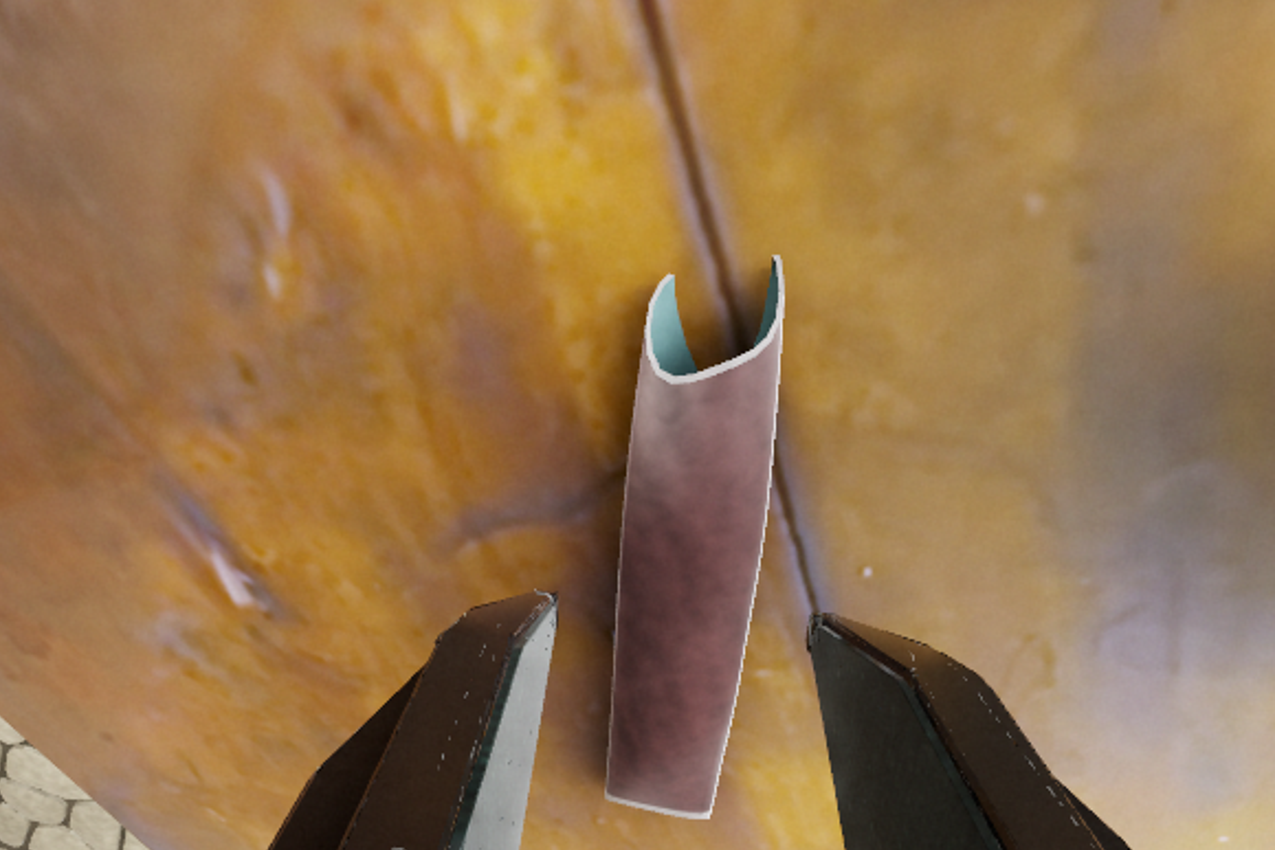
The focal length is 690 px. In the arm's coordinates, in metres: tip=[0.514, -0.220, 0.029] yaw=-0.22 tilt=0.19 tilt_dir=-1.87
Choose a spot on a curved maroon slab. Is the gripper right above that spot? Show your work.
Curved maroon slab: pixel (691, 666)
Where the gripper would land: (681, 587)
Gap right in the picture ≈ 0.003 m
Gap up in the picture ≈ -0.018 m
Picture right, in the arm's axes = (cos(yaw), sin(yaw)) = (cos(-0.22), sin(-0.22)) = (0.976, -0.218)
Picture up, in the arm's axes = (-sin(yaw), cos(yaw)) = (0.218, 0.976)
Move = gap right · picture right + gap up · picture up = 0.003 · (0.976, -0.218) + (-0.018) · (0.218, 0.976) = (-0.001, -0.018) m
Goal = tip + move = (0.514, -0.220) + (-0.001, -0.018) = (0.513, -0.238) m
Distance to move = √((-0.001)² + (-0.018)²) = 0.018 m
Lined up (within 0.02 m)? 0.018 < 0.02, so yes
